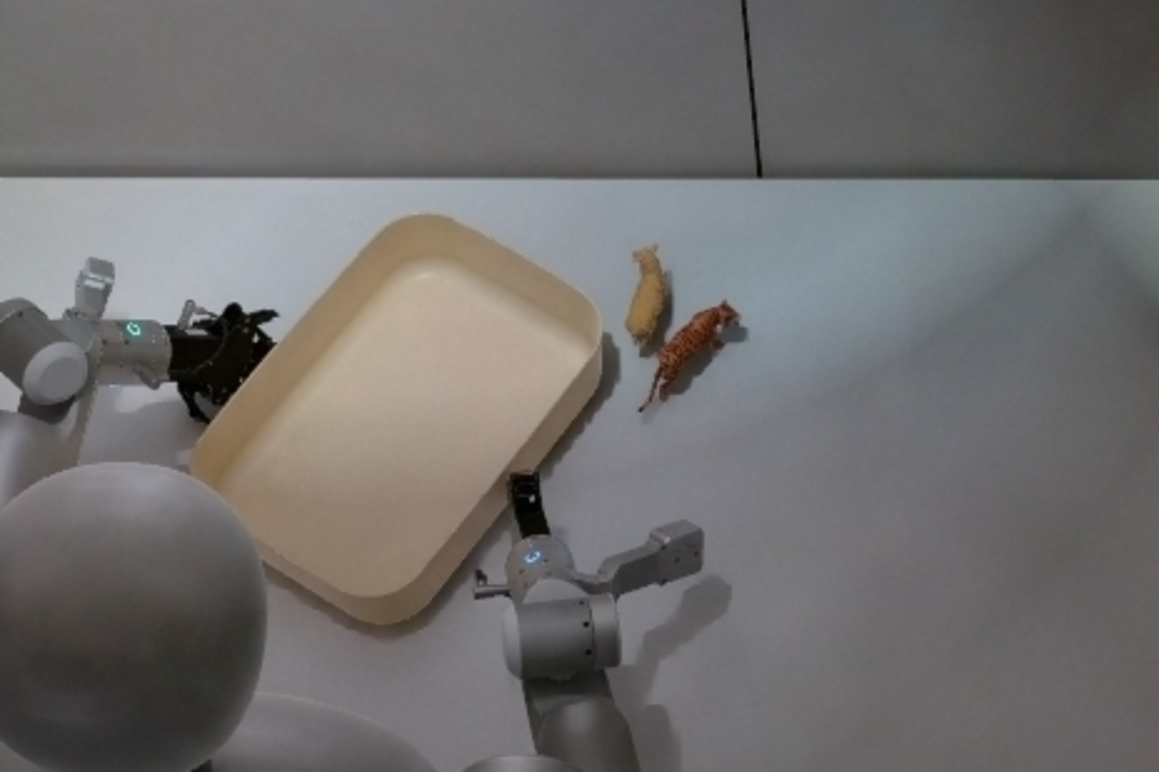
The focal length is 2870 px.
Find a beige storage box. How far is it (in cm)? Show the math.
Location: (388, 346)
Opposite edges: (275, 569), (523, 254)
Size in pixels = √((523 − 275)² + (569 − 254)²) = 401 px
Real size ≈ 36.5 cm
Distance from the camera = focal length × real size ÷ size in pixels = 2870 × 36.5 ÷ 401 = 261.2 cm
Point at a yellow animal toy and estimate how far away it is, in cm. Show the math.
Location: (650, 283)
Opposite edges: (640, 357), (652, 244)
Size in pixels = √((652 − 640)² + (357 − 244)²) = 114 px
Real size ≈ 10.3 cm
Distance from the camera = focal length × real size ÷ size in pixels = 2870 × 10.3 ÷ 114 = 259.3 cm
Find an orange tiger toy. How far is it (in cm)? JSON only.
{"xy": [673, 358], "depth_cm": 256.3}
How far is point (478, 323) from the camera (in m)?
2.648
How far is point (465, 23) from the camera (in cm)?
256.1
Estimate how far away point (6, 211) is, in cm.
273.9
